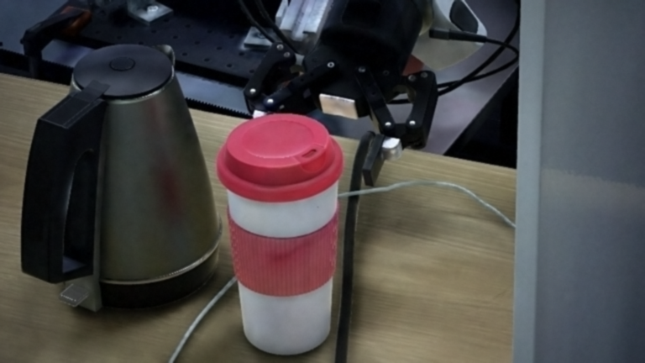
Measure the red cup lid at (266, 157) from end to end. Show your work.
Real size: about 9.5 cm
Endpoints: (216, 157), (343, 157)
Size in pixels = 343 - 216 = 127 px
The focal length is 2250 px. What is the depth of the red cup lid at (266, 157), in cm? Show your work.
Depth = focal length * real size / size in pixels = 2250 * 9.5 / 127 = 168.3 cm
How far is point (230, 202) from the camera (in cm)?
170.0
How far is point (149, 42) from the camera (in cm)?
227.0
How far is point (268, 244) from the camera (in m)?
1.689
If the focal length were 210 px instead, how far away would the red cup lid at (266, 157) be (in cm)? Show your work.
Depth = focal length * real size / size in pixels = 210 * 9.5 / 127 = 15.7 cm
